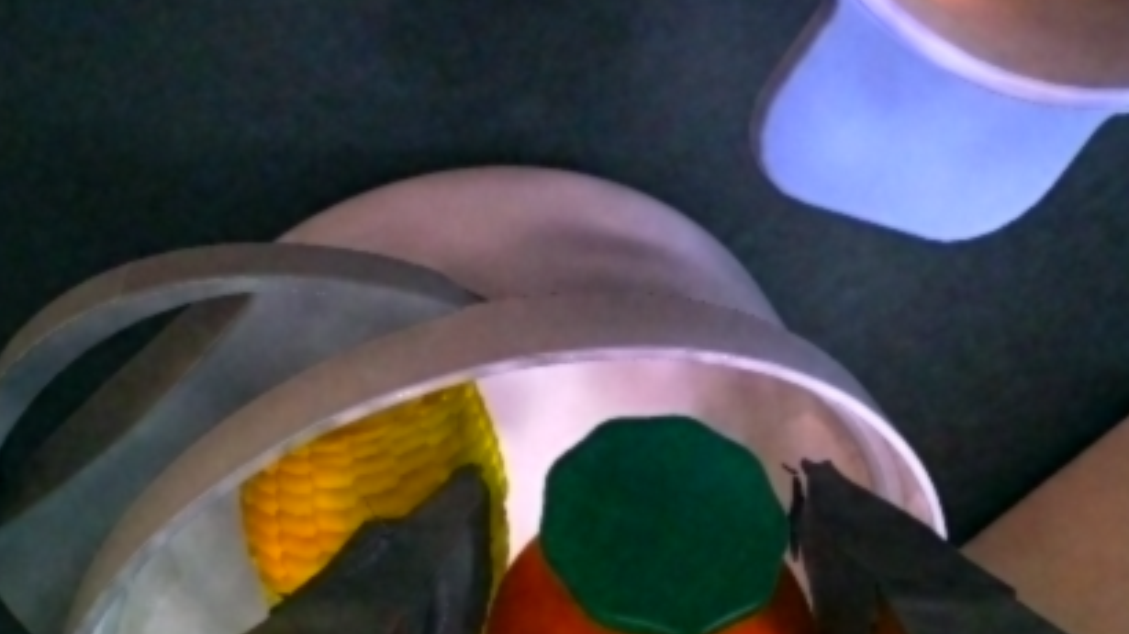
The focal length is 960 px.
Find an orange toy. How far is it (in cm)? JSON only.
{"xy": [648, 588], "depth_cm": 8.1}
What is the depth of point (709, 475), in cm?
9.0
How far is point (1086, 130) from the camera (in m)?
0.11
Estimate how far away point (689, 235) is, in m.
0.14
